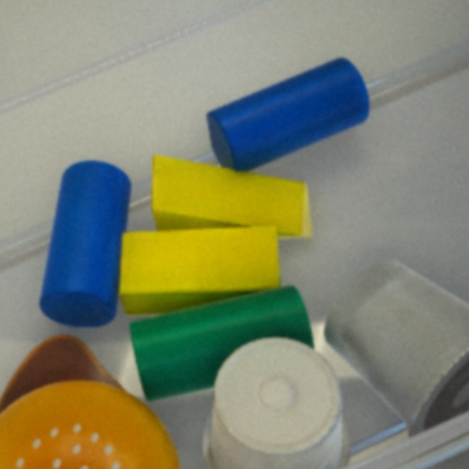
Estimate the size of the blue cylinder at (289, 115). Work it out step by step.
True span ≈ 6.6 cm
Endpoints: (212, 148), (365, 84)
Span in pixels = √((365 - 212)² + (148 - 84)²) = 166 px
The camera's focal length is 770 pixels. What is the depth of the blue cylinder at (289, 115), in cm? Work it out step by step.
Distance = focal length × true span / span in pixels = 770 × 6.6 / 166 = 30.6 cm
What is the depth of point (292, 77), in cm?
31.8
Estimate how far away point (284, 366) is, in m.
0.23
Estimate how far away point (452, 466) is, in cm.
25.6
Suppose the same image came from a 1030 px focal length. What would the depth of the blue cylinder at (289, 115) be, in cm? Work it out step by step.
Distance = focal length × true span / span in pixels = 1030 × 6.6 / 166 = 41.0 cm
